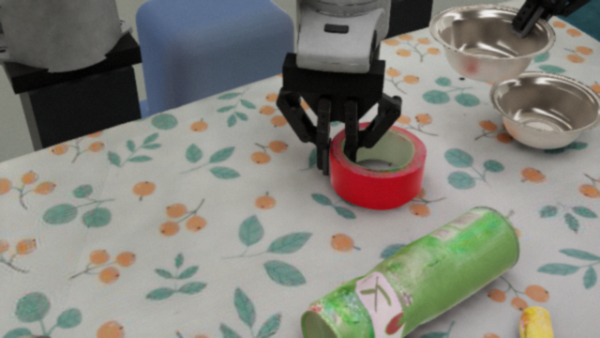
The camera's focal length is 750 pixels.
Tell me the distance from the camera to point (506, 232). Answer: Roughly 67.7 cm
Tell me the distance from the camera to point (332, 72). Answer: Roughly 66.2 cm
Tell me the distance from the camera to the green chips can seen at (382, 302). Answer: Roughly 61.3 cm
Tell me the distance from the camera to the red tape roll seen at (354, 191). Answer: Roughly 78.1 cm
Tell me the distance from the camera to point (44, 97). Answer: Roughly 97.5 cm
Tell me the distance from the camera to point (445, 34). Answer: Roughly 82.0 cm
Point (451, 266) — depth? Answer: Roughly 64.3 cm
